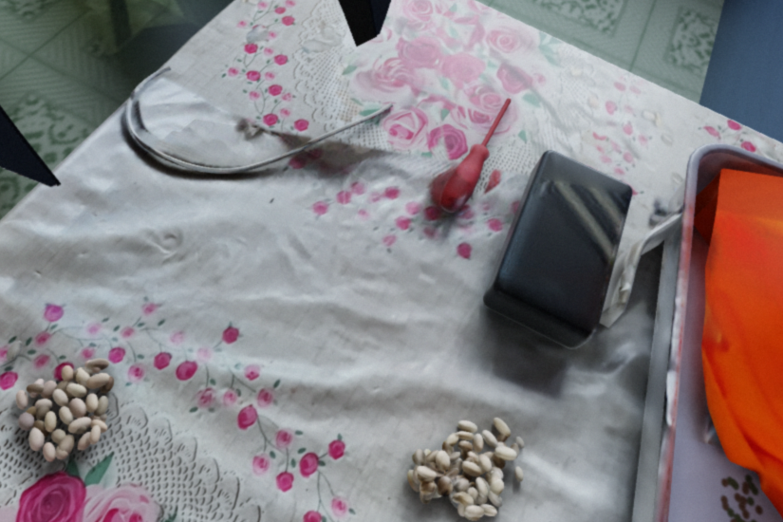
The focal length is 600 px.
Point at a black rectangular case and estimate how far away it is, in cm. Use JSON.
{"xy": [554, 251], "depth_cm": 40.3}
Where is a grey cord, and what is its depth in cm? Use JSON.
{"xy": [134, 94], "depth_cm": 45.8}
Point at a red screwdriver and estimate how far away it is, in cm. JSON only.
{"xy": [453, 200], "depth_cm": 42.9}
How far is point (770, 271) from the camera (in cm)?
38.5
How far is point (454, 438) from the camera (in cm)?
35.2
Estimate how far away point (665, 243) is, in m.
0.447
